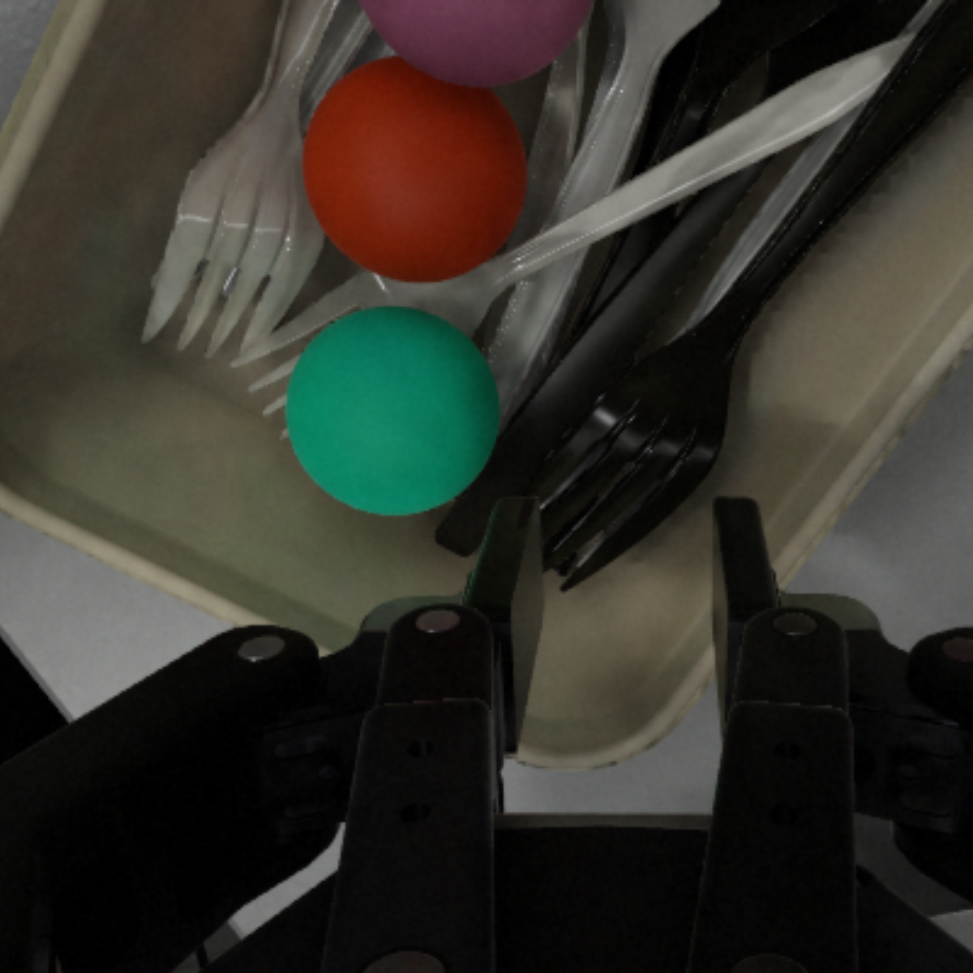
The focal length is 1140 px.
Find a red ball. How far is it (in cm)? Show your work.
Location: (385, 144)
Edges: (306, 136), (520, 213)
Size in pixels = √((520 − 306)² + (213 − 136)²) = 227 px
Real size ≈ 3.8 cm
Depth = focal length × real size ÷ size in pixels = 1140 × 3.8 ÷ 227 = 19.1 cm
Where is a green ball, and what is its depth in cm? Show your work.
Location: (375, 441)
Edges: (317, 335), (468, 486)
Size in pixels = √((468 − 317)² + (486 − 335)²) = 214 px
Real size ≈ 3.9 cm
Depth = focal length × real size ÷ size in pixels = 1140 × 3.9 ÷ 214 = 20.8 cm
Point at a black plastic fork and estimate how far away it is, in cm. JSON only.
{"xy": [640, 409], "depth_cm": 22.0}
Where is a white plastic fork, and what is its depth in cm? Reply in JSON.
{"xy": [237, 225], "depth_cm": 20.4}
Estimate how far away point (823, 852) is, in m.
0.090
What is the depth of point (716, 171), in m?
0.212
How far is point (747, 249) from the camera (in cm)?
23.6
